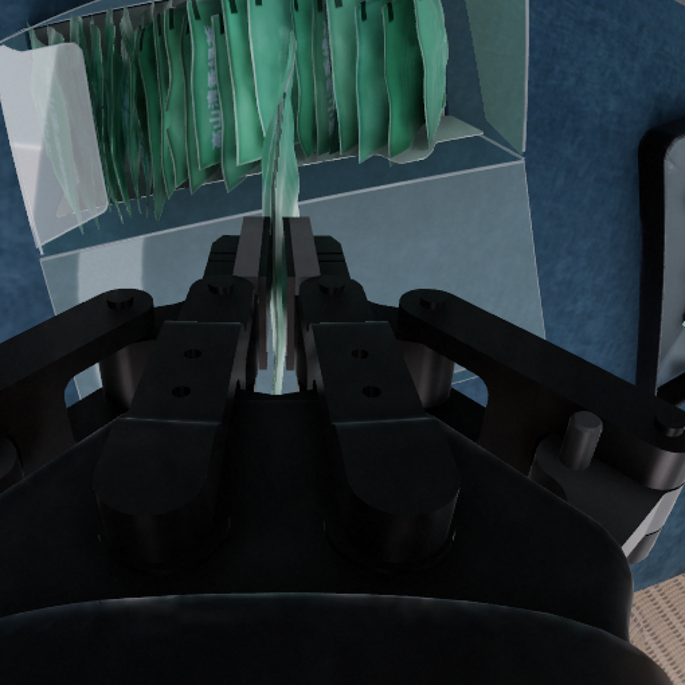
the depth at the green sachet at pixel column 117, row 67?
Answer: Roughly 24.9 centimeters.
From the camera, how far is pixel column 371, row 388?
Answer: 8.4 centimeters, roughly.
what is distance of pixel column 359, row 341 to the camera
Answer: Its depth is about 9.3 centimeters.
How far from the camera would you say pixel column 337, row 32 is?
Answer: Roughly 28.7 centimeters from the viewpoint.
In terms of distance to the camera, which is greater: pixel column 323, row 332 or pixel column 648, row 66?
Answer: That would be pixel column 648, row 66.
how far behind pixel column 301, row 579, depth-wise, is pixel column 12, row 296?
Answer: Roughly 29.4 centimeters.
Compute the norm of the vector from the green sachet at pixel column 117, row 67 to pixel column 648, row 66.
Answer: About 36.4 centimeters apart.
